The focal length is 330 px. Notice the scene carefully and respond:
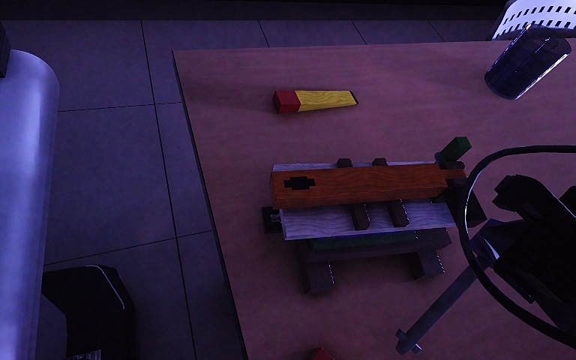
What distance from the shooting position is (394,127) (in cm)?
48.0

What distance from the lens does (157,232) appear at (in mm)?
1077

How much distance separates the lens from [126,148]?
3.981ft

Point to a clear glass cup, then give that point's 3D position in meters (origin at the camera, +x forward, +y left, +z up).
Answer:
(516, 74), at (0.544, -0.381, 0.176)

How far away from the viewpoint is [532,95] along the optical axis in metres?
0.606

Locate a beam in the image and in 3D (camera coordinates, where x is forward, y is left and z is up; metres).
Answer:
(385,179), at (0.287, -0.086, 0.000)

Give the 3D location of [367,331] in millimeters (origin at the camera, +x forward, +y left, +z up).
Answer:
(320, -78, -149)

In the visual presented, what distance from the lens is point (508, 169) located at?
0.486 metres

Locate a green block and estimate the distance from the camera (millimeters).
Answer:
(446, 154), 308 millimeters

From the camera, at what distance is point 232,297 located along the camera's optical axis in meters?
0.310

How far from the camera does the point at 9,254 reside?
0.979 feet

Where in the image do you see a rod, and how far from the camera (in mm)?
[434, 316], 243 mm

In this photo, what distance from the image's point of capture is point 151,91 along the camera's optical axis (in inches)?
54.41

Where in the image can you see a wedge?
[286, 102]

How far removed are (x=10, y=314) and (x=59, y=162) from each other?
1033 millimetres

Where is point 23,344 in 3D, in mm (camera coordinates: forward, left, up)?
(278, 226, -141)

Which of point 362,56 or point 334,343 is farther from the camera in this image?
point 362,56

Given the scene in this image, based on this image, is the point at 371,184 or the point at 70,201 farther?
the point at 70,201

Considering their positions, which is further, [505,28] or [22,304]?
[505,28]

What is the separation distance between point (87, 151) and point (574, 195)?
1.337 m

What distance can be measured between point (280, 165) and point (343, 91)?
0.780 ft

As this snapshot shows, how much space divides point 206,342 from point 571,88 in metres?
1.072
